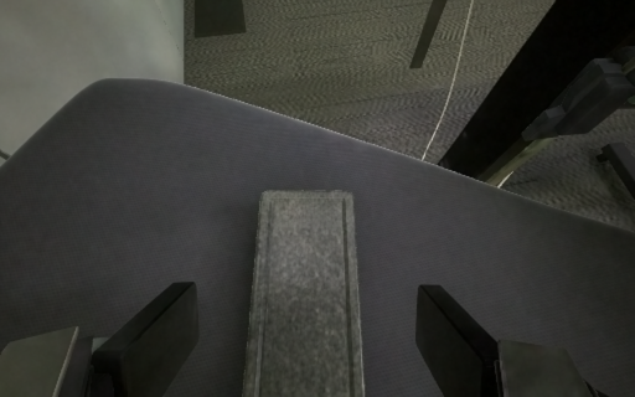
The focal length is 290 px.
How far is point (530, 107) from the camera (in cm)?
35.4
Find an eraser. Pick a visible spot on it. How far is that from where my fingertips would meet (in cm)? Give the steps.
Where the fingertips would meet: pixel (308, 300), depth ≈ 10.3 cm
Eraser: pixel (295, 258), depth ≈ 13.5 cm
Forward = object depth - fingertip depth = 13.5 - 10.3 = 3.2 cm
Right of the fingertips ≈ -0.7 cm
Down from the fingertips ≈ -0.8 cm
Total distance = √(forward² + right² + down²) = √(3.2² + (-0.7)² + (-0.8)²) = 3.4 cm
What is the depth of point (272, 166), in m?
0.192
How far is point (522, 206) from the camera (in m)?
0.188
